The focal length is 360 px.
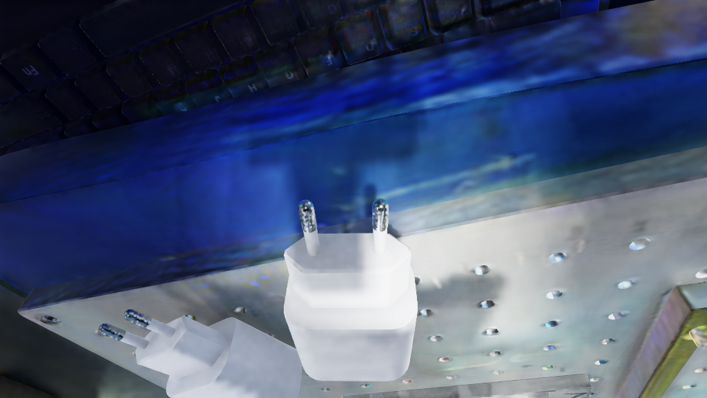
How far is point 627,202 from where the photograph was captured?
0.349ft

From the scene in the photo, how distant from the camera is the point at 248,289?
0.472 ft

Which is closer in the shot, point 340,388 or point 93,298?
point 93,298

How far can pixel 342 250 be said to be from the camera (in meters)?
0.101

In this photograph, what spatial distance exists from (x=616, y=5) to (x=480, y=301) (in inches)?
5.72

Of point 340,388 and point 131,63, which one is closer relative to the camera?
point 131,63

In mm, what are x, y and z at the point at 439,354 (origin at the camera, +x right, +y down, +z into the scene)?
(43, 78, 183)

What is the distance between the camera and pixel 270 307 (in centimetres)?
15.4

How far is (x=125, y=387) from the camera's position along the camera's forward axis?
0.832ft

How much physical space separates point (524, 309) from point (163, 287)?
5.74 inches

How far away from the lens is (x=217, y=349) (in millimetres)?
143

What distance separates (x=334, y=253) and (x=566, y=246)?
0.079m

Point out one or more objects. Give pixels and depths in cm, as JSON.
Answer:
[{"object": "white charger plug", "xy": [373, 317], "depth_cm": 10.7}]

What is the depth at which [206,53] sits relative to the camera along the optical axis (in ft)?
0.520

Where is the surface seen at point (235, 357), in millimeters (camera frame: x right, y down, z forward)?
(-46, 62, 143)

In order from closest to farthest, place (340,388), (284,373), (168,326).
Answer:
1. (168,326)
2. (284,373)
3. (340,388)

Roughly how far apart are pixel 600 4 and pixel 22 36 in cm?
25.0

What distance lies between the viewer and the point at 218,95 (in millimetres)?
172
